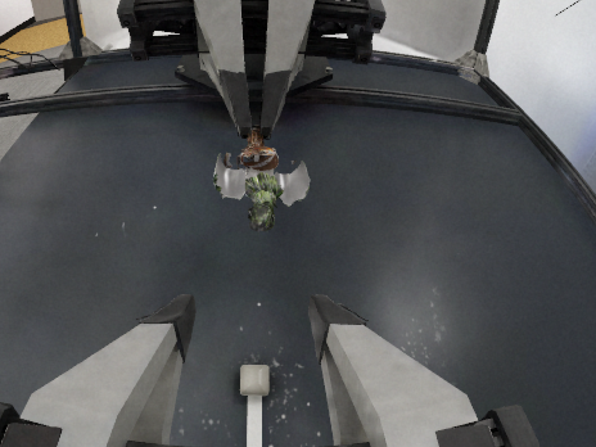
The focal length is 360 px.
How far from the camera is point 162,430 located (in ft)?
0.31

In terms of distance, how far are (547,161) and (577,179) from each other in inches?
2.57

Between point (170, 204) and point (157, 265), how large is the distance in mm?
67

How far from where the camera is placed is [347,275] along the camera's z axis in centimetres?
27.2

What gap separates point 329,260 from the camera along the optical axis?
0.28m

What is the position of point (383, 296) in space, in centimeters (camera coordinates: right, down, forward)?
(6.5, 5.4, 26.2)

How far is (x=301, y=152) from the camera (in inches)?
14.84

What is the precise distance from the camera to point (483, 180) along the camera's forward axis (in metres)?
0.38

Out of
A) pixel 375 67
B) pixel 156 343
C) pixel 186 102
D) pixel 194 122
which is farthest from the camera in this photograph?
pixel 375 67

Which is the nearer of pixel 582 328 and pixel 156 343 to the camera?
pixel 156 343

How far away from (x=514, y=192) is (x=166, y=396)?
411 mm

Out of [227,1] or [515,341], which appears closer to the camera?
[227,1]

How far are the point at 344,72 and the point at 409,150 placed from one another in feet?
0.73

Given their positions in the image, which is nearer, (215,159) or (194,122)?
(215,159)

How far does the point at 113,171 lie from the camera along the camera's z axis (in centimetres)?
33.1

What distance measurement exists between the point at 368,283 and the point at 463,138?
0.944 ft

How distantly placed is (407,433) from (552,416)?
23.3cm

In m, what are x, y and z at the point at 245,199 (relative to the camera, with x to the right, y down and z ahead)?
(-0.046, -0.021, 0.319)

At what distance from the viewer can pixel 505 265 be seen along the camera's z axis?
0.962 ft

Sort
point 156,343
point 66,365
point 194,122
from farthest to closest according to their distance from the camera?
point 194,122 → point 66,365 → point 156,343

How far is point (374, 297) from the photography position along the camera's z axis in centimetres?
26.0

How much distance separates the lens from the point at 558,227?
0.34 meters

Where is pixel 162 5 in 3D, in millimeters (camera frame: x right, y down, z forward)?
(-69, -117, 158)
